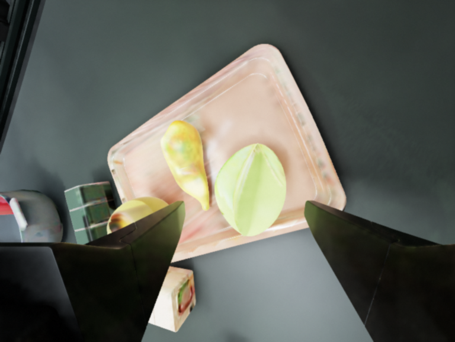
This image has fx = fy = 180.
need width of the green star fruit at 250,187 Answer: 5.8 cm.
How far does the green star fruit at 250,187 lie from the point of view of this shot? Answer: 12.1 cm.
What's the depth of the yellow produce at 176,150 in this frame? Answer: 14.7 cm.
